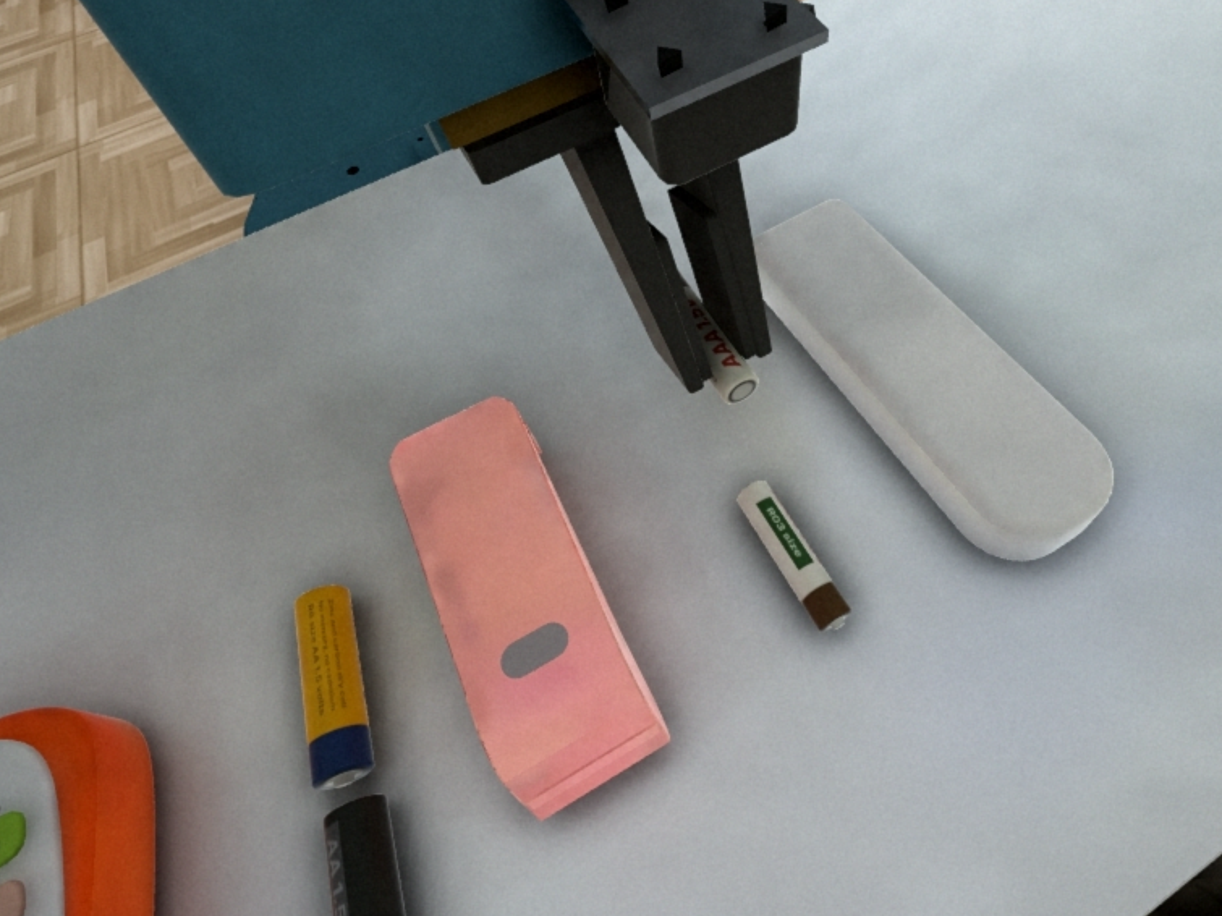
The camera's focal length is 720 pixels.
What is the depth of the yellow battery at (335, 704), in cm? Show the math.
True span ≈ 5.0 cm
Edges: (324, 585), (344, 786)
Apparent span = √((344 - 324)² + (786 - 585)²) = 202 px
Distance = focal length × true span / apparent span = 720 × 5.0 / 202 = 17.8 cm
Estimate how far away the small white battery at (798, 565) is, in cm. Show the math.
True span ≈ 4.5 cm
Edges: (746, 486), (839, 627)
Apparent span = √((839 - 746)² + (627 - 486)²) = 169 px
Distance = focal length × true span / apparent span = 720 × 4.5 / 169 = 19.2 cm
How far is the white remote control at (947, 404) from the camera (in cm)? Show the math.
True span ≈ 12.9 cm
Edges: (771, 228), (1077, 534)
Apparent span = √((1077 - 771)² + (534 - 228)²) = 433 px
Distance = focal length × true span / apparent span = 720 × 12.9 / 433 = 21.5 cm
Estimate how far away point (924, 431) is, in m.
0.198
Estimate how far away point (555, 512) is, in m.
0.179
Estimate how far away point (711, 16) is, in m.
0.099
